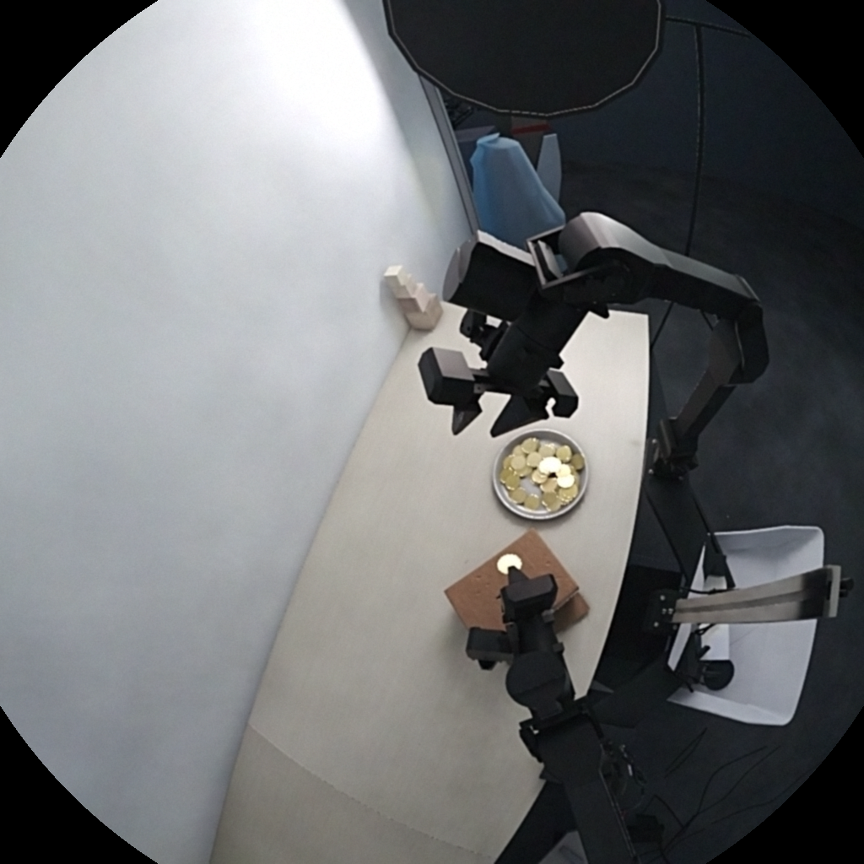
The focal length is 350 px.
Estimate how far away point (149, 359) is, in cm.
40.0
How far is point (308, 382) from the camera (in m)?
0.727
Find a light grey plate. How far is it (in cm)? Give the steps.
Pixel: (564, 441)
Edge pixels: (492, 474), (588, 474)
Size in pixels = 588 − 492 = 96 px
Physical size ≈ 20.4 cm
Distance from the camera = focal length × physical size / size in pixels = 350 × 20.4 / 96 = 74.4 cm
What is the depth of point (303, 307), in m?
0.668
